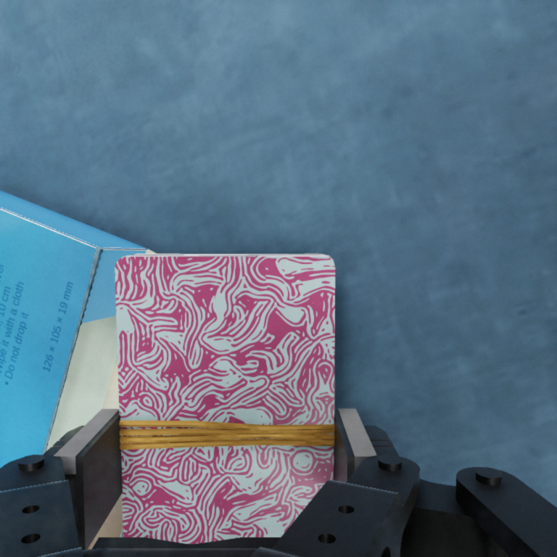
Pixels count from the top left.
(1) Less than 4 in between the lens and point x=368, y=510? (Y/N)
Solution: Y
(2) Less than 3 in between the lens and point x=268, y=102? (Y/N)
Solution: N
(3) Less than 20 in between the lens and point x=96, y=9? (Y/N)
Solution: Y
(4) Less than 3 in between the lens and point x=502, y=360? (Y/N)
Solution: N
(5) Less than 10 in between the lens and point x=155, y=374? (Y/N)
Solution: Y
